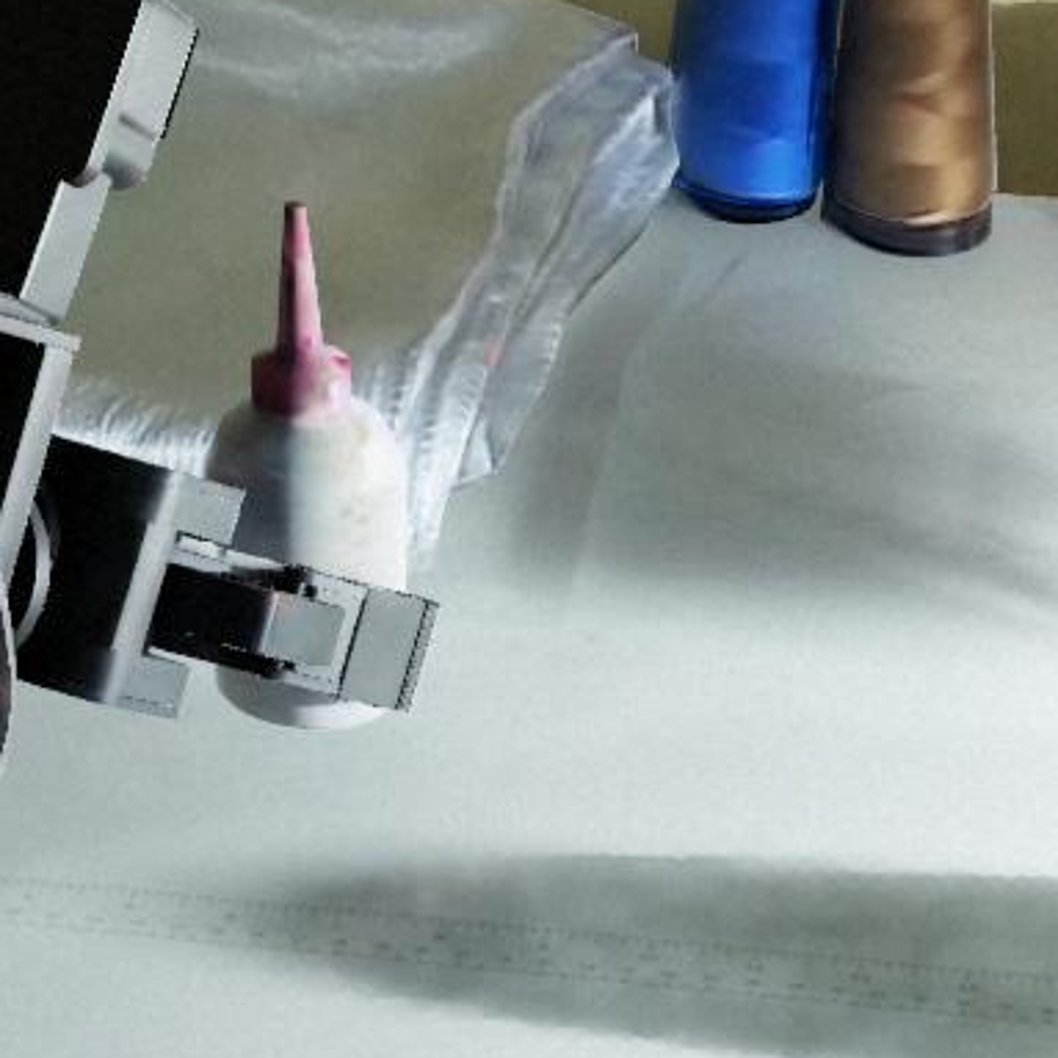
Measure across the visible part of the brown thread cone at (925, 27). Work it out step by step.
Physical size ≈ 4.3 cm
Edge pixels: (843, 23), (991, 31)
Size in pixels = sqrt((991 - 843)^2 + (31 - 23)^2) = 148 px
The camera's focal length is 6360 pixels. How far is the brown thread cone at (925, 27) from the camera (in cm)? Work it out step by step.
Distance from the camera = focal length * physical size / size in pixels = 6360 * 4.3 / 148 = 184.8 cm
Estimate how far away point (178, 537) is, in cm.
141.2
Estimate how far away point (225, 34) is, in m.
1.887
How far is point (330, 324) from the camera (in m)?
1.729
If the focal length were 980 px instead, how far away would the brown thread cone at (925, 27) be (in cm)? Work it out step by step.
Distance from the camera = focal length * physical size / size in pixels = 980 * 4.3 / 148 = 28.5 cm
